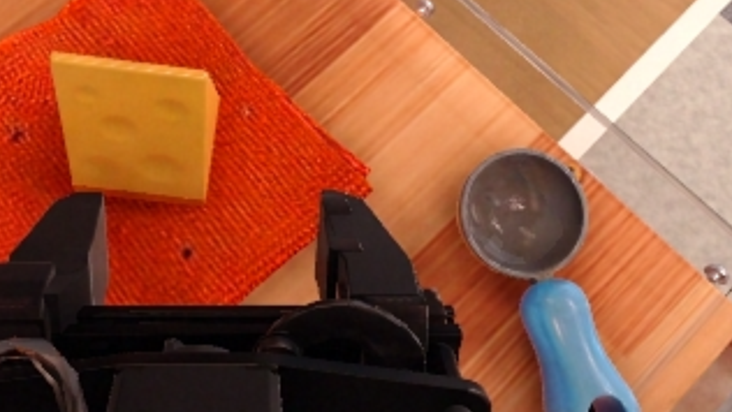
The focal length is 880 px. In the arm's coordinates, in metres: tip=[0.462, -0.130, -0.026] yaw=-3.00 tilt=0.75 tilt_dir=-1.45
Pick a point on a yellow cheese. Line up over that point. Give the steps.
Yellow cheese: pixel (126, 135)
Going straight down, the gripper lands at: (216, 266)
Offset right in the picture ≈ -0.023 m
Offset up in the picture ≈ 0.028 m
Picture right, in the arm's axes = (cos(yaw), sin(yaw)) = (cos(-3.00), sin(-3.00)) = (-0.990, -0.141)
Picture up, in the arm's axes = (-sin(yaw), cos(yaw)) = (0.141, -0.990)
Move = offset right × picture right + offset up × picture up = -0.023 × (-0.990, -0.141) + 0.028 × (0.141, -0.990) = (0.027, -0.024) m
Target = tip + move = (0.462, -0.130) + (0.027, -0.024) = (0.489, -0.154) m
Length of the move = √(0.027² + (-0.024)²) = 0.036 m
Lined up already (within 0.02 m)? 0.036 ≥ 0.02, so no
